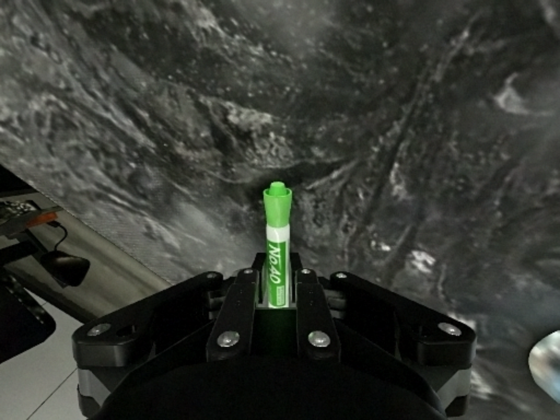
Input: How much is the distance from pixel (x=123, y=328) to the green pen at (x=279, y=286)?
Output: ~10.4 cm
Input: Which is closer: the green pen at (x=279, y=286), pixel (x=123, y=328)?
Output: Closer: pixel (x=123, y=328)
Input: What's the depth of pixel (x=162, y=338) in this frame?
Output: It's about 8.9 cm away.
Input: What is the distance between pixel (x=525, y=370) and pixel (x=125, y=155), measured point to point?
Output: Roughly 47.6 cm in a straight line.
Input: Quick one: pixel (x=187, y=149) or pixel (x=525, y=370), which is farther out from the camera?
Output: Pixel (x=525, y=370) sits farther back.
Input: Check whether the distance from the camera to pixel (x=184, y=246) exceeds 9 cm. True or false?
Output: true
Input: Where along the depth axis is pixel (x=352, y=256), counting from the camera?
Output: I'd estimate 19.5 cm.
